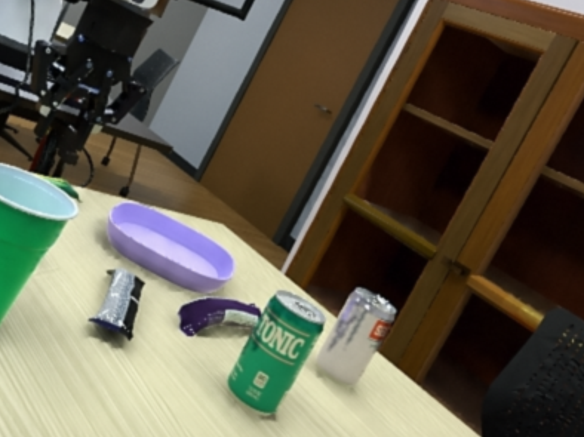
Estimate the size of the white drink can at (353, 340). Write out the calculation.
Physical size ≈ 11.5 cm
Opposite edges: (331, 380), (378, 296)
Apparent size = sqrt((378 - 331)^2 + (380 - 296)^2) = 96 px
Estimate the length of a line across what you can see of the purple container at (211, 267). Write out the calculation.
Physical size ≈ 17.9 cm
Opposite edges: (108, 217), (228, 280)
Apparent size = sqrt((228 - 108)^2 + (280 - 217)^2) = 136 px
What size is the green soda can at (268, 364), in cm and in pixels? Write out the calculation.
Physical size ≈ 11.6 cm
Opposite edges: (245, 408), (304, 299)
Apparent size = sqrt((304 - 245)^2 + (408 - 299)^2) = 124 px
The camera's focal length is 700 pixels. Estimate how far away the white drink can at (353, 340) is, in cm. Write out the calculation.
Depth = focal length * physical size / apparent size = 700 * 11.5 / 96 = 83.9 cm
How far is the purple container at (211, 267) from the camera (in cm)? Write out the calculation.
Depth = focal length * physical size / apparent size = 700 * 17.9 / 136 = 92.1 cm
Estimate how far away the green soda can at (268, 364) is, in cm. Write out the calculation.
Depth = focal length * physical size / apparent size = 700 * 11.6 / 124 = 65.5 cm
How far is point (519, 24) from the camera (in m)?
1.75
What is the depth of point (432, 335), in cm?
169.2
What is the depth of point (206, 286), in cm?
87.5
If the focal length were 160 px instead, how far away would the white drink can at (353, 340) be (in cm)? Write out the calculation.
Depth = focal length * physical size / apparent size = 160 * 11.5 / 96 = 19.2 cm
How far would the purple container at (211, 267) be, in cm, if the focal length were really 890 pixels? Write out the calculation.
Depth = focal length * physical size / apparent size = 890 * 17.9 / 136 = 117.1 cm
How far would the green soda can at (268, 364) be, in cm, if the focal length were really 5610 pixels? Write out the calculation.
Depth = focal length * physical size / apparent size = 5610 * 11.6 / 124 = 524.8 cm
